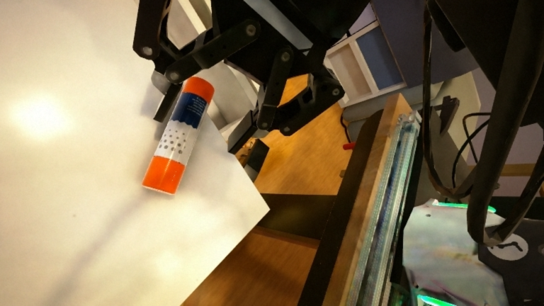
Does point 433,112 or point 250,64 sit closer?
point 250,64

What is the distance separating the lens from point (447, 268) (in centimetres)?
30.8

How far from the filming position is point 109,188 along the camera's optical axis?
0.604 feet

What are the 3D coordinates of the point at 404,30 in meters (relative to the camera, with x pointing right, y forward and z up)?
(0.620, 1.107, 0.570)

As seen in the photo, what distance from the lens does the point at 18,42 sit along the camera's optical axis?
164 millimetres

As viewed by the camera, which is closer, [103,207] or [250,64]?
[250,64]

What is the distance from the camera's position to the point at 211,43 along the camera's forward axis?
0.449 feet

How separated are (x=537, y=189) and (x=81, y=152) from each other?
29.2cm

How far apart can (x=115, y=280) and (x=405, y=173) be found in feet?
1.408

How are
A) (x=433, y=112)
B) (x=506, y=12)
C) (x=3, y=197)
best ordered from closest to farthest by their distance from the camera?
(x=506, y=12) < (x=3, y=197) < (x=433, y=112)

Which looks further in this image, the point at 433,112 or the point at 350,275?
the point at 433,112

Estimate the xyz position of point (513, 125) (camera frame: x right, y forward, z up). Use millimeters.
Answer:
(65, 64, 7)

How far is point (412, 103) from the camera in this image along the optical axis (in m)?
1.250

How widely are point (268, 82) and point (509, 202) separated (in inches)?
28.33

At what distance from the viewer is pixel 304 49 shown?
15.0cm

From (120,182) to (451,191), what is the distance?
0.216 metres

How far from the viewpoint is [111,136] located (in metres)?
0.189

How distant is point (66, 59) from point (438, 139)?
1.910 feet

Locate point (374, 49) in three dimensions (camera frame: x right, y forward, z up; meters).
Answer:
(0.551, 1.277, 0.559)

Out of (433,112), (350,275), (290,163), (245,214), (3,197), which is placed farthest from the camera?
(290,163)

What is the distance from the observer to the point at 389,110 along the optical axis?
511 millimetres

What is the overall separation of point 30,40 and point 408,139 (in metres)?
0.511

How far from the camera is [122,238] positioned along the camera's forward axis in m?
0.185
